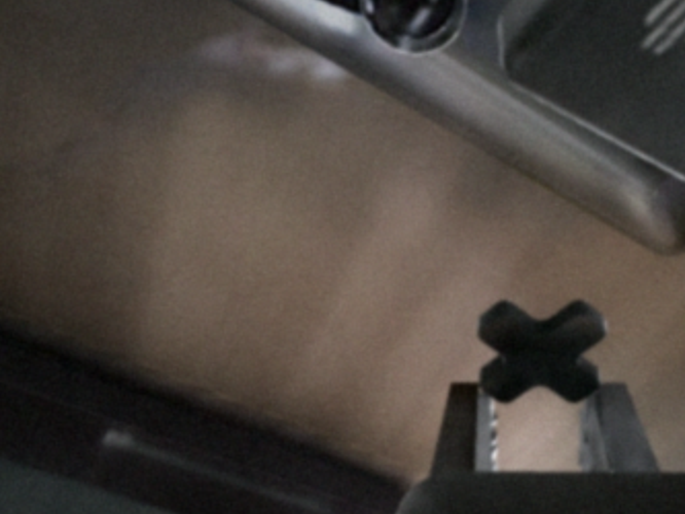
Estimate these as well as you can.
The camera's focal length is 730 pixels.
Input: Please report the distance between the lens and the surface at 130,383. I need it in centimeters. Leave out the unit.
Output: 18.4
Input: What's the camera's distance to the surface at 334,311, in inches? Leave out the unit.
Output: 6.3
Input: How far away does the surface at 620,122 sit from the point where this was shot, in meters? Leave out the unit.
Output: 0.100
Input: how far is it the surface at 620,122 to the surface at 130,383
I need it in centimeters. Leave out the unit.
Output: 13.1
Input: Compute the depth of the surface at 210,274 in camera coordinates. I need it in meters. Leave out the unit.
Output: 0.156
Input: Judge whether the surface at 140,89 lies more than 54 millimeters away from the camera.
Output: Yes.
